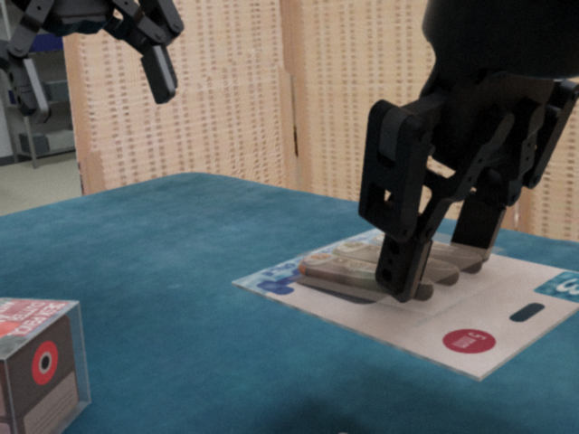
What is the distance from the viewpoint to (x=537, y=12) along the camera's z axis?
24.5 centimetres

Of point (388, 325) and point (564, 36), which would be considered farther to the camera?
point (388, 325)

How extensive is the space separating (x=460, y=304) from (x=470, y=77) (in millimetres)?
117

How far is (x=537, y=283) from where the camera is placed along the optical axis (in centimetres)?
34.1

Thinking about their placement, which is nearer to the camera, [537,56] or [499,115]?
[537,56]

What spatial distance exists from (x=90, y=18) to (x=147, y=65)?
0.172ft

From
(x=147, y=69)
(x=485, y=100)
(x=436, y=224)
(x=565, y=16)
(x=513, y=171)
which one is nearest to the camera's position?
(x=565, y=16)

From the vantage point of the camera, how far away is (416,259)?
31.1 cm

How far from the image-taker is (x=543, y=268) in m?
0.361

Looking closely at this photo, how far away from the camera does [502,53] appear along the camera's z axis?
25.5 centimetres

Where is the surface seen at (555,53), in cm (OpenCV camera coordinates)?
(10.3, -6.3, 25.3)

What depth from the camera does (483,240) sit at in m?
0.357

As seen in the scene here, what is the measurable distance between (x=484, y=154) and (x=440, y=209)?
31 millimetres

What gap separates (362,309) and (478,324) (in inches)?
2.25

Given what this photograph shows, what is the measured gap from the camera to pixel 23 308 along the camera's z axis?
1.487ft

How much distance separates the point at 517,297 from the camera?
1.073 ft

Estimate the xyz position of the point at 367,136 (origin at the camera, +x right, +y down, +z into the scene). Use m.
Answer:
(0.033, -0.033, 0.273)

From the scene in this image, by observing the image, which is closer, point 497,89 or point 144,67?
point 497,89

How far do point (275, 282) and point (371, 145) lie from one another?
13.0 centimetres

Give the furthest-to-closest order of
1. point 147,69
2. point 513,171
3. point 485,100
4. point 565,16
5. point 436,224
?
point 147,69, point 513,171, point 436,224, point 485,100, point 565,16

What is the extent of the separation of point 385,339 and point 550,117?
14.6 cm

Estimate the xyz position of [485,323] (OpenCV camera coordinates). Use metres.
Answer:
(0.090, 0.049, 0.302)

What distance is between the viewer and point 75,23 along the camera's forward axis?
0.441 m
